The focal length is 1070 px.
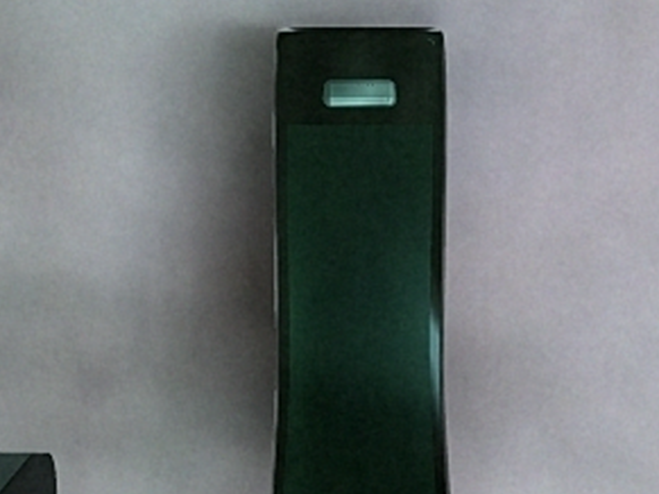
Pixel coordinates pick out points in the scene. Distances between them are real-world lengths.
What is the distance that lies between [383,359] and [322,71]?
0.04 m

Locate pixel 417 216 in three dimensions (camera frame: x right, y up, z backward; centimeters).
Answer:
(1.3, 0.5, -15.7)

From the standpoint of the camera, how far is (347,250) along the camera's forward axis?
0.518 ft

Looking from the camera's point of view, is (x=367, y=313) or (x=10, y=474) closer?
(x=10, y=474)

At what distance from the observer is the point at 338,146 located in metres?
0.16

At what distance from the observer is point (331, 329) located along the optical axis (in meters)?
0.16

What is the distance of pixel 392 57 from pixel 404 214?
23 millimetres

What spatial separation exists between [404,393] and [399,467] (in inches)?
0.44

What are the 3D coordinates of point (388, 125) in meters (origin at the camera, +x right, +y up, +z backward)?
(0.009, 0.018, -0.158)

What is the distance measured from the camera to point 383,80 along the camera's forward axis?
15.7cm

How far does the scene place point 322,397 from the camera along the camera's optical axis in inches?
6.25

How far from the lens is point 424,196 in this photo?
0.16m

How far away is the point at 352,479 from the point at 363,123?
5.3 cm

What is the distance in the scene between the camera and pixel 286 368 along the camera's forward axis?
159 mm

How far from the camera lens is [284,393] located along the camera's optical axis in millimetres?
160

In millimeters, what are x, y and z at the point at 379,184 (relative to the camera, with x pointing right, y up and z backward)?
(7, 9, -158)

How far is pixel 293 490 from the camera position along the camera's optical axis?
160 mm

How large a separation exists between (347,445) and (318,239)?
3.1cm

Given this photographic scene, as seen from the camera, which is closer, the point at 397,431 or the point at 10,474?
the point at 10,474
